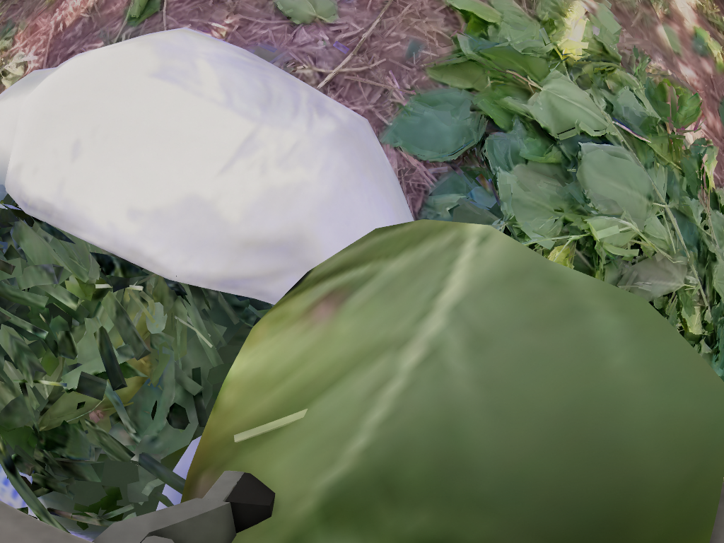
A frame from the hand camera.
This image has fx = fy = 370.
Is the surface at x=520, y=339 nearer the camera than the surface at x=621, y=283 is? Yes.
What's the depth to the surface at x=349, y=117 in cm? 24.7 centimetres.
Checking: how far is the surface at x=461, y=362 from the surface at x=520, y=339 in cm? 1.3 centimetres.
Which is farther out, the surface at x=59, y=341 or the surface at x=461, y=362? The surface at x=59, y=341.
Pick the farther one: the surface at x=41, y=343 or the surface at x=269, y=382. The surface at x=41, y=343.
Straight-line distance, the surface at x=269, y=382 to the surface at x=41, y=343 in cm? 18.7 centimetres.
